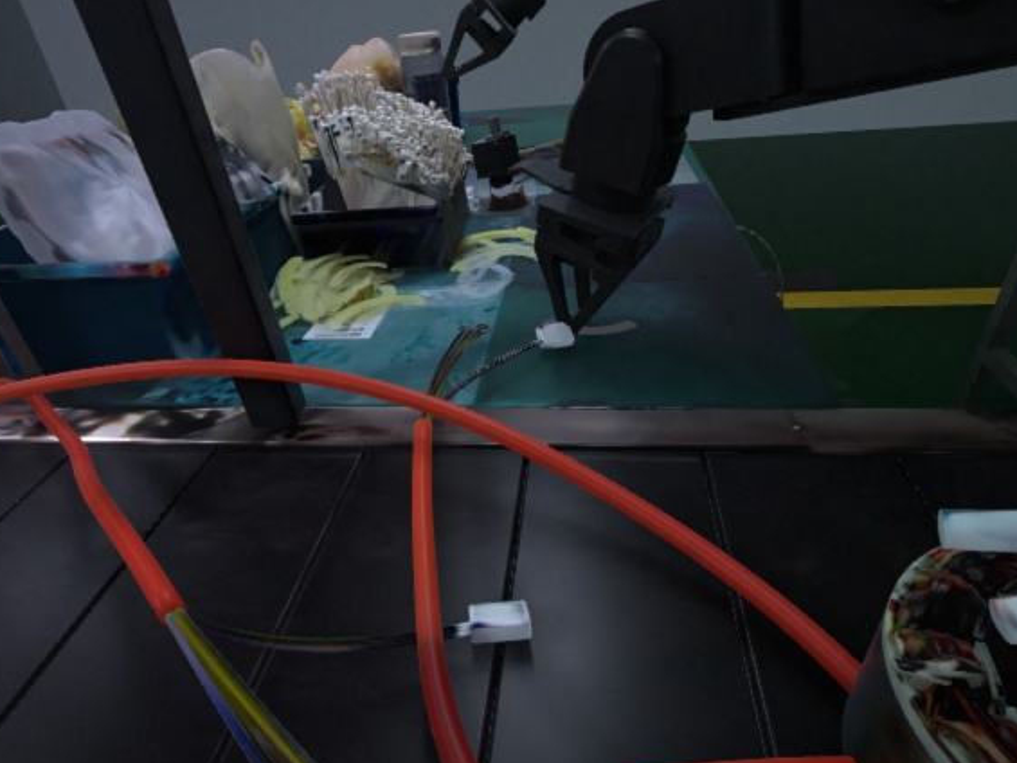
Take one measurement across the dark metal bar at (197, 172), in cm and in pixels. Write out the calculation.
Physical size: about 4.0 cm
Edges: (153, 191), (224, 162)
Apparent size = sqrt((224 - 153)^2 + (191 - 162)^2) = 77 px
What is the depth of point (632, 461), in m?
0.357
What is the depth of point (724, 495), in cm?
32.8
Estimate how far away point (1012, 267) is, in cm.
140.8
